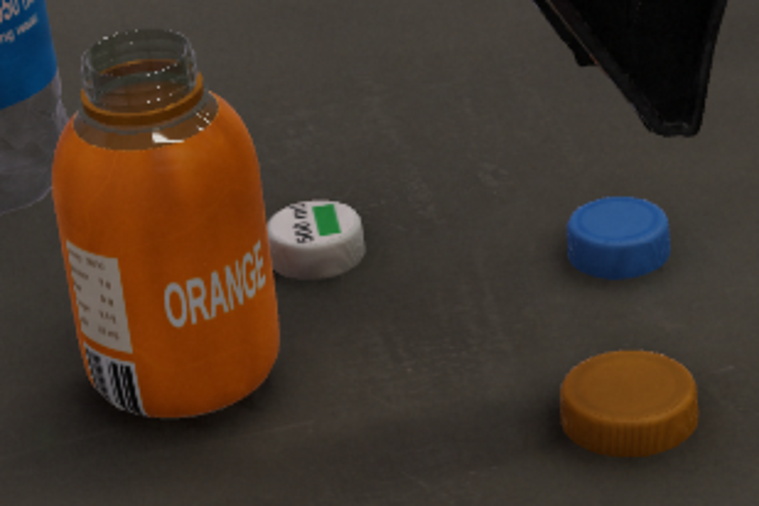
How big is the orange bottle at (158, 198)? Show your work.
Real size ≈ 11.7 cm
Opposite edges: (130, 29), (194, 415)
Size in pixels = √((194 - 130)² + (415 - 29)²) = 391 px
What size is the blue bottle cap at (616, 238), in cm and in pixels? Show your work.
Real size ≈ 3.3 cm
Opposite edges: (568, 238), (670, 238)
Size in pixels = 670 - 568 = 102 px
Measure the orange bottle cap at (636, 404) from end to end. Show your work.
Real size ≈ 3.9 cm
Opposite edges: (560, 404), (696, 404)
Size in pixels = 696 - 560 = 136 px
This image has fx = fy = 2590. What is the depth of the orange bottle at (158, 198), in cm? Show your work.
Depth = focal length × real size / size in pixels = 2590 × 11.7 / 391 = 77.5 cm
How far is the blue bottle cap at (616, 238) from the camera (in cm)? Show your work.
Depth = focal length × real size / size in pixels = 2590 × 3.3 / 102 = 83.8 cm
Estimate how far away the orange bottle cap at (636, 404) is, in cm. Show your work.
Depth = focal length × real size / size in pixels = 2590 × 3.9 / 136 = 74.3 cm
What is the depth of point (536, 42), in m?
0.983
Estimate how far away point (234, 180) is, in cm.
75.7
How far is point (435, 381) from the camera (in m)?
0.794
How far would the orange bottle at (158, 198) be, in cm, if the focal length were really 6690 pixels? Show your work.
Depth = focal length × real size / size in pixels = 6690 × 11.7 / 391 = 200.2 cm
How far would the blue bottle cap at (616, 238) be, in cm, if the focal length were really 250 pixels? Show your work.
Depth = focal length × real size / size in pixels = 250 × 3.3 / 102 = 8.1 cm
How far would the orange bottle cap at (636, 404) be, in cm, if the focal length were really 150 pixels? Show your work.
Depth = focal length × real size / size in pixels = 150 × 3.9 / 136 = 4.3 cm
